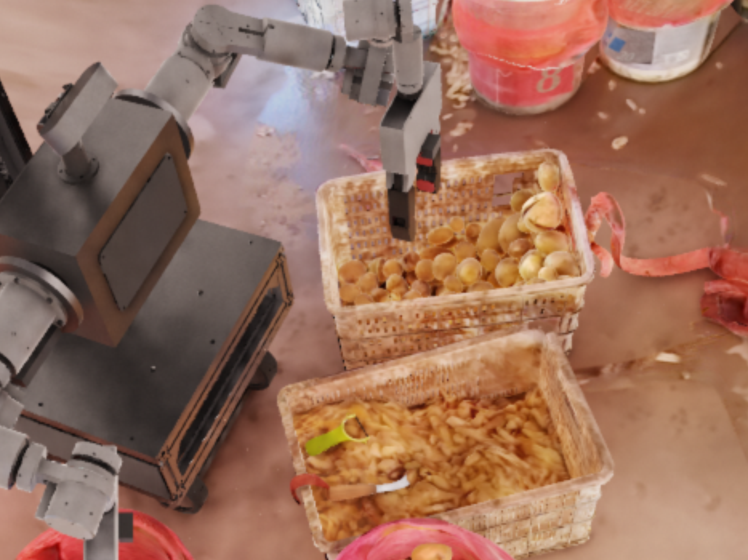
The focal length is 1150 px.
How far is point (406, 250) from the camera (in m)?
2.610
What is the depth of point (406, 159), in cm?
198.0
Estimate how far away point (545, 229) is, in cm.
231.7
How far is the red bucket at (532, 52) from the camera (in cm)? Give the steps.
Real size ≈ 35.2 cm
Edge pixels: (452, 16), (608, 16)
Size in pixels = 608 − 452 = 156 px
Distance = focal length × real size / size in pixels = 1150 × 35.2 / 156 = 259.5 cm
